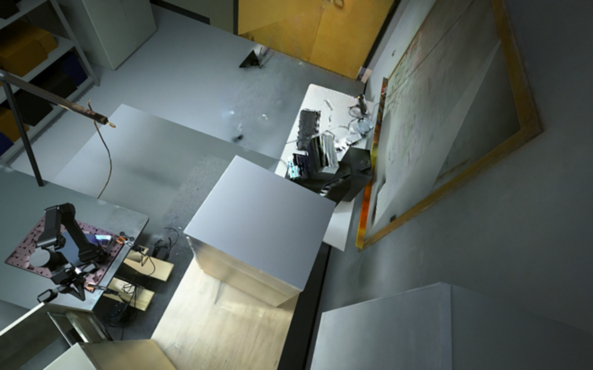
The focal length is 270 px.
the spot at pixel (46, 282) z distance from camera:
137 cm
more distant: the spot at pixel (80, 232) or the spot at pixel (203, 229):
the spot at pixel (80, 232)
farther from viewpoint the spot at pixel (179, 166) vs the spot at pixel (203, 325):
the spot at pixel (179, 166)
the spot at pixel (157, 213) observed depth:
251 cm
range to the spot at pixel (183, 177):
273 cm
